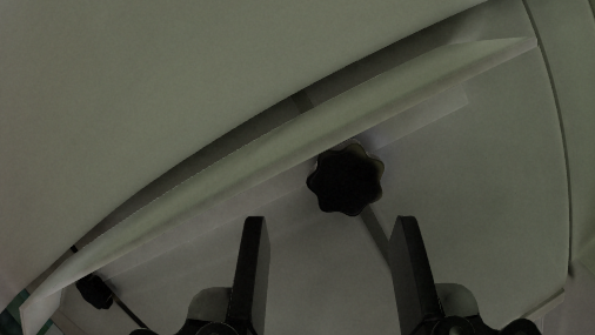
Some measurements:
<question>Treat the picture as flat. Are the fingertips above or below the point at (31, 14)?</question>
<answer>below</answer>
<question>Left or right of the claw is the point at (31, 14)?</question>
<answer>left</answer>
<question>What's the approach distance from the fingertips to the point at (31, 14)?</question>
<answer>2.2 in</answer>
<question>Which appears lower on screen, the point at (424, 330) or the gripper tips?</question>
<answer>the point at (424, 330)</answer>
